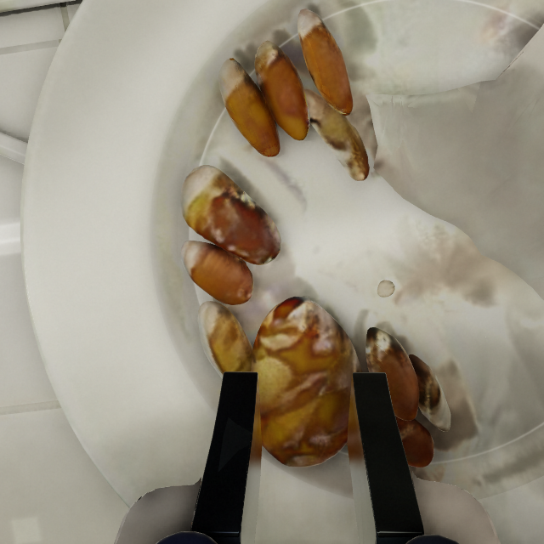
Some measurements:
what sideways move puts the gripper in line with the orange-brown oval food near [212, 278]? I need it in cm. left 2.5
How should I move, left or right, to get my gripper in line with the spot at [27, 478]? left
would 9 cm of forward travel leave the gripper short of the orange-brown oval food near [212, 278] No
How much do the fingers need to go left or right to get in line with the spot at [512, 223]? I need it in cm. right 5.7
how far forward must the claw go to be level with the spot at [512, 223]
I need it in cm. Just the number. 4.5
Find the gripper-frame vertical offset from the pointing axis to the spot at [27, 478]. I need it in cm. down 6.5
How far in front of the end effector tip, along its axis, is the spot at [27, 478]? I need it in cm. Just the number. 3.4
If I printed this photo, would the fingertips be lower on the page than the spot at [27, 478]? No
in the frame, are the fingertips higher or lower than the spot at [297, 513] Higher
